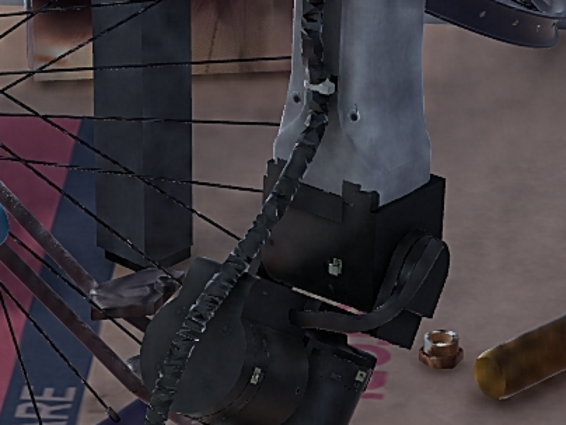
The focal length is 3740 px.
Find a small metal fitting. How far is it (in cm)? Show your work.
Position in the image: (437, 354)
Edges: (420, 349), (462, 349)
Size in the image = 462 − 420 = 42 px
True size ≈ 2.6 cm
Depth = focal length × true size / size in the image = 3740 × 2.6 / 42 = 231.5 cm
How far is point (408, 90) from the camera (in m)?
1.749
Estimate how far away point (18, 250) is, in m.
2.463
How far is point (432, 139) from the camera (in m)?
2.632
